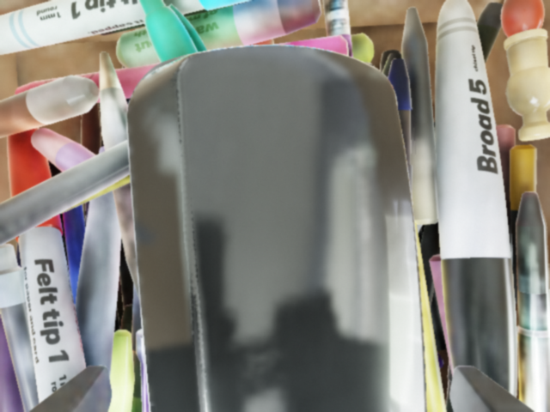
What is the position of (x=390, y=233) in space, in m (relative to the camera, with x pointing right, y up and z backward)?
(0.026, -0.006, -0.095)

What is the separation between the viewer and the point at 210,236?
0.080m

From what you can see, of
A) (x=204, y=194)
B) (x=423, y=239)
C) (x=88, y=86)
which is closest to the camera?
(x=204, y=194)

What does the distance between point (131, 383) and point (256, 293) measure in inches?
2.89

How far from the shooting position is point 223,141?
8.1cm

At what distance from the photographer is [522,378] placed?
12.9 centimetres

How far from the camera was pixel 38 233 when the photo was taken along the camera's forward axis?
0.124 metres

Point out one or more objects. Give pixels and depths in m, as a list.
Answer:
- black eyeglass case (337, 305): 0.089 m
- dark grey writing implement (105, 170): 0.105 m
- stout marker (479, 224): 0.120 m

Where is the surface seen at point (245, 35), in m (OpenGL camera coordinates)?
(-0.009, 0.050, -0.123)

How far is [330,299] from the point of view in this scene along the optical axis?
0.088m

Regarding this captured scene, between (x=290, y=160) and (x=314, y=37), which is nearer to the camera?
(x=290, y=160)

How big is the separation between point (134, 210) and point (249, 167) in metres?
0.027

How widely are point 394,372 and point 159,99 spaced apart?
0.258 feet

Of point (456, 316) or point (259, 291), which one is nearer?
point (259, 291)

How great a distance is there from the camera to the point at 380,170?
9.5 cm

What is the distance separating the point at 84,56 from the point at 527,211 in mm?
171

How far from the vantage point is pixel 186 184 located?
0.080 meters

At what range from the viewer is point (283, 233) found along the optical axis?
84mm
